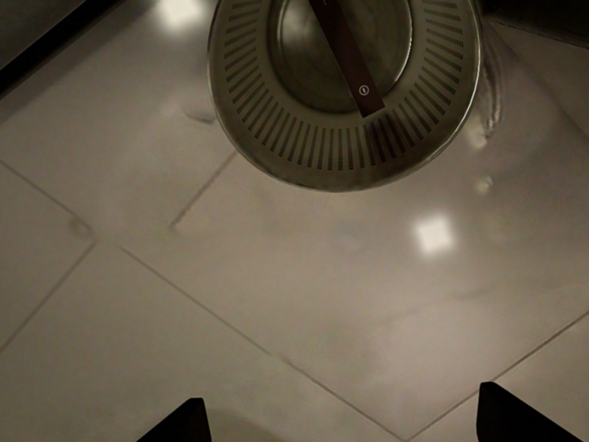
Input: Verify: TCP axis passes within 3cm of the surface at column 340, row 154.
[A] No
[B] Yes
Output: A
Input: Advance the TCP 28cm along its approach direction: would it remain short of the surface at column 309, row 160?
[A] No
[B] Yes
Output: B
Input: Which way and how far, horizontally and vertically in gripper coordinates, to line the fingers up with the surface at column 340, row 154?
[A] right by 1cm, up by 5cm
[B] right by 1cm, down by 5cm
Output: B
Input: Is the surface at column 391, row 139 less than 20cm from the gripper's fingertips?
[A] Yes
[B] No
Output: B
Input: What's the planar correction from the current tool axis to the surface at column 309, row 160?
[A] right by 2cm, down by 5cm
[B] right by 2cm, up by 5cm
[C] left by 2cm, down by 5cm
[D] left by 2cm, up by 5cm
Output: C
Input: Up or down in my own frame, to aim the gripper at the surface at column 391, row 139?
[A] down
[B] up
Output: A
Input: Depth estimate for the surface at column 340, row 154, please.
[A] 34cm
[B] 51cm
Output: B
